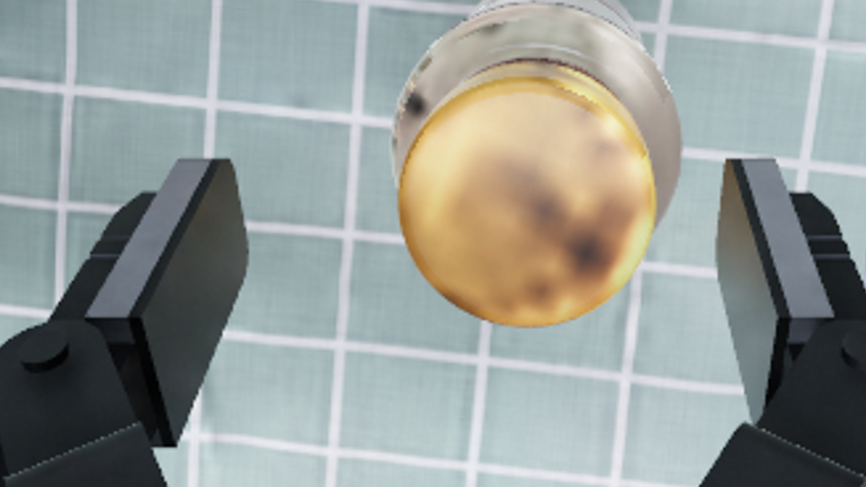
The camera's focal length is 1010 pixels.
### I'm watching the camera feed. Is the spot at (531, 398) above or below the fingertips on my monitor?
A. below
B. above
A

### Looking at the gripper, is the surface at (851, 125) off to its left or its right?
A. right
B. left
A

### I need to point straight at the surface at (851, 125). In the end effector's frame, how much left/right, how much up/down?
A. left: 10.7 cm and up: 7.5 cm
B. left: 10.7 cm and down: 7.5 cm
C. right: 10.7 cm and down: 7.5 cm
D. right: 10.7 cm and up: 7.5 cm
C

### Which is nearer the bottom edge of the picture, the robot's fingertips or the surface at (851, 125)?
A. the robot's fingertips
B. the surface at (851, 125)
A

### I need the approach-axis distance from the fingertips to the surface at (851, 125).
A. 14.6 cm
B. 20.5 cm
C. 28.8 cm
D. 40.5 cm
A

